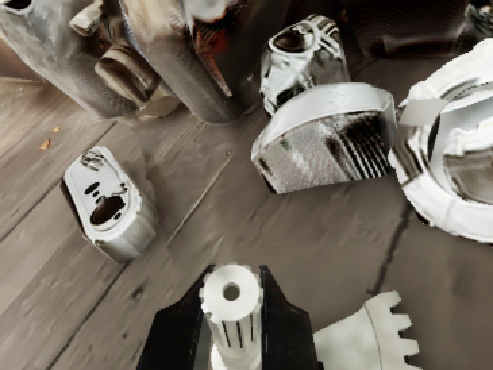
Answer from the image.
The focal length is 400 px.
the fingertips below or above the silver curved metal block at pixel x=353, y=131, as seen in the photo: below
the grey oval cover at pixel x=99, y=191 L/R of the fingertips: left
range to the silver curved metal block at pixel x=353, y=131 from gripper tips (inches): 4.8
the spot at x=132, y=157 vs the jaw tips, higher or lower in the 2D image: higher
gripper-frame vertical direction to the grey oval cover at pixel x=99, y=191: down
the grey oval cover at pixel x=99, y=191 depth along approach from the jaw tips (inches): 6.9
